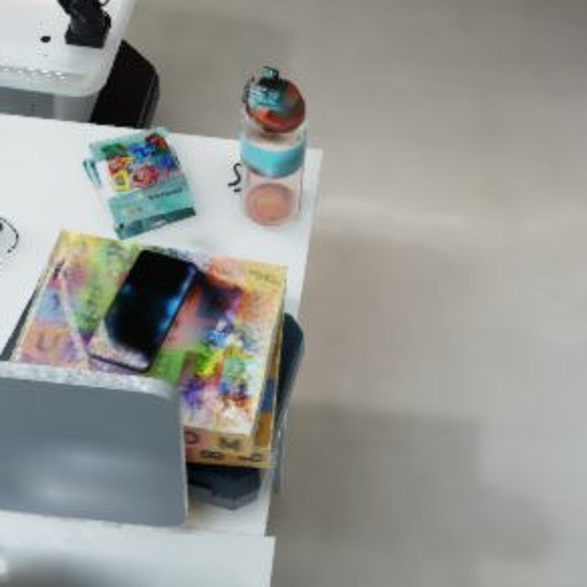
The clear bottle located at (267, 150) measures 10 cm across.
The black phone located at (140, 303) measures 8 cm across.
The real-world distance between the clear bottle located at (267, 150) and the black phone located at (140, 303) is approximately 33 cm.
